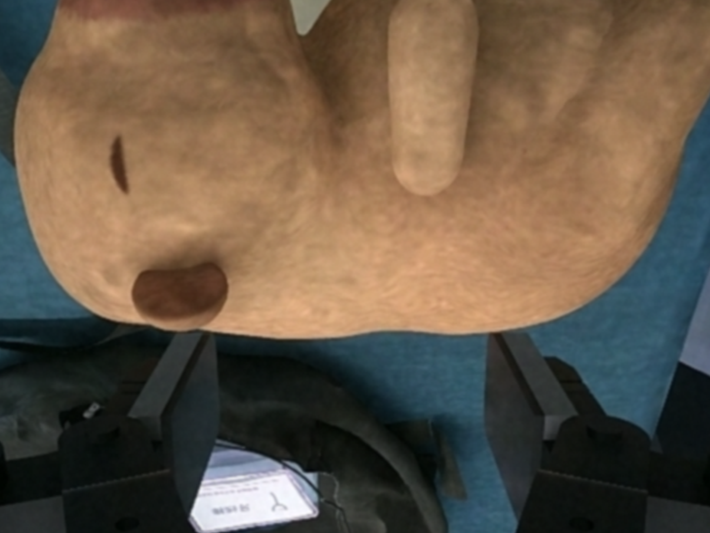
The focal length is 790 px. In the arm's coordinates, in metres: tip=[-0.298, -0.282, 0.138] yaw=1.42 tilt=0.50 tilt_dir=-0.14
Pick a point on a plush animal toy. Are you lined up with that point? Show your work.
Plush animal toy: at (469, 160)
Going straight down, the gripper lands at: (346, 86)
Gap right in the image ≈ 0.033 m
Gap up in the image ≈ -0.008 m
Image right, in the arm's axes = (cos(yaw), sin(yaw)) = (cos(1.42), sin(1.42)) = (0.150, 0.989)
Image up, in the arm's axes = (-sin(yaw), cos(yaw)) = (-0.989, 0.150)
Move = gap right × image right + gap up × image up = 0.033 × (0.150, 0.989) + (-0.008) × (-0.989, 0.150) = (0.013, 0.031) m
Target = tip + move = (-0.298, -0.282) + (0.013, 0.031) = (-0.285, -0.251) m
Length of the move = √(0.013² + 0.031²) = 0.034 m
Lined up (within 0.02 m)? 0.034 ≥ 0.02, so no
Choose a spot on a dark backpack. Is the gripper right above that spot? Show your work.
Dark backpack: at (358, 469)
Going straight down, the gripper lands at: (346, 86)
Gap right in the image ≈ 0.007 m
Gap up in the image ≈ -0.320 m
Image right, in the arm's axes = (cos(yaw), sin(yaw)) = (cos(1.42), sin(1.42)) = (0.150, 0.989)
Image up, in the arm's axes = (-sin(yaw), cos(yaw)) = (-0.989, 0.150)
Move = gap right × image right + gap up × image up = 0.007 × (0.150, 0.989) + (-0.320) × (-0.989, 0.150) = (0.318, -0.041) m
Target = tip + move = (-0.298, -0.282) + (0.318, -0.041) = (0.020, -0.323) m
Length of the move = √(0.318² + (-0.041)²) = 0.321 m
Lined up (within 0.02 m)? 0.321 ≥ 0.02, so no
